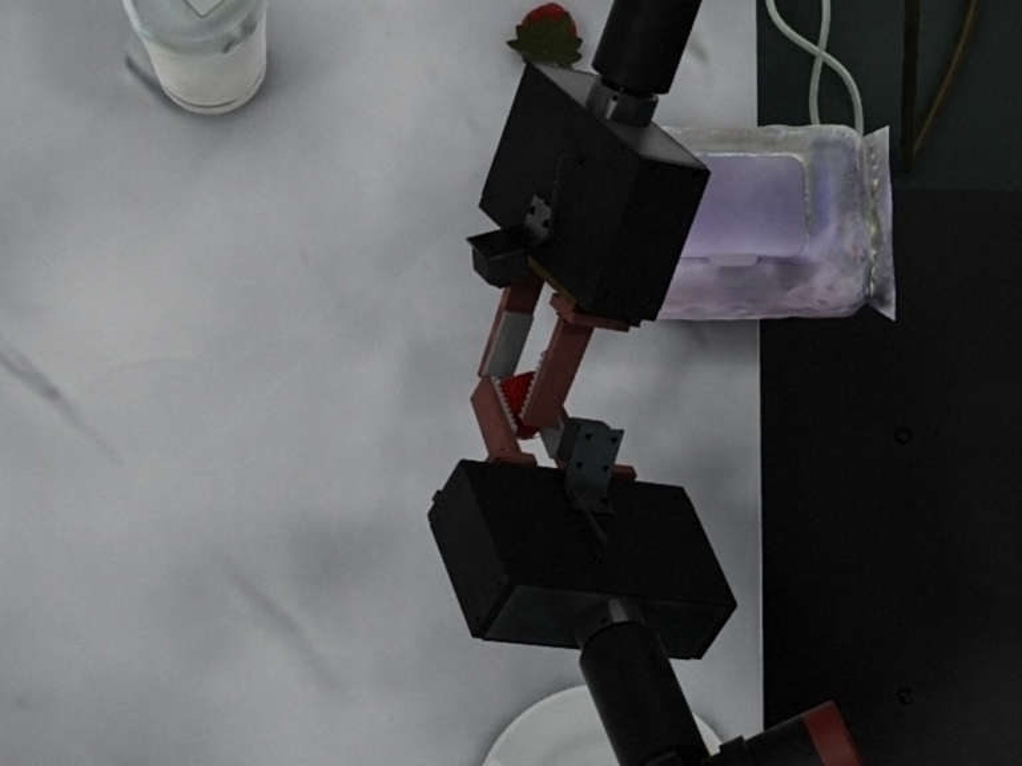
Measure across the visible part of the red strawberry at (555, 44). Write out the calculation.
Actual span ≈ 4.0 cm
Edges: (524, 18), (575, 62)
Span in the image = √((575 − 524)² + (62 − 18)²) = 67 px
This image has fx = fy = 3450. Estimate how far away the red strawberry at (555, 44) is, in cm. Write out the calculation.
Distance = focal length × actual span ÷ span in the image = 3450 × 4.0 ÷ 67 = 206.0 cm
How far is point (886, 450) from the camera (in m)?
2.47
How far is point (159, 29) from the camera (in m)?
1.90
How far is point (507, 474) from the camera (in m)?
1.79
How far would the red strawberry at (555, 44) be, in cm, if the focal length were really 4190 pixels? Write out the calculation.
Distance = focal length × actual span ÷ span in the image = 4190 × 4.0 ÷ 67 = 250.1 cm
